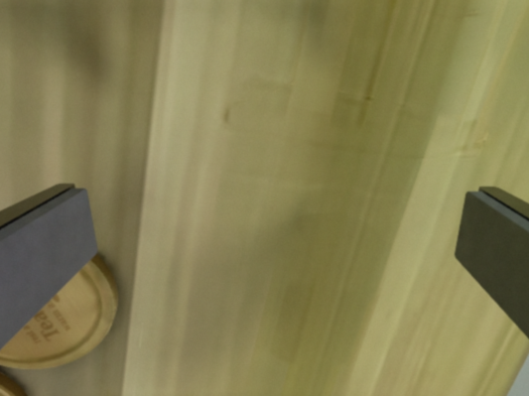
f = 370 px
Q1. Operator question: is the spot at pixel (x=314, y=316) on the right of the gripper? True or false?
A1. True

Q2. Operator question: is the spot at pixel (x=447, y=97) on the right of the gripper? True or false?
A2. True

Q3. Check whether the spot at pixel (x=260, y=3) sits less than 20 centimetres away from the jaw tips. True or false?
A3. True

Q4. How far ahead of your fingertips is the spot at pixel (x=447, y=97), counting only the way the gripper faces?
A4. About 115 millimetres

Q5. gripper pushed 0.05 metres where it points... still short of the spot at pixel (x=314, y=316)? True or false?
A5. True

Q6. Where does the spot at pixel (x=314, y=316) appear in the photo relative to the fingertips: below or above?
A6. Below

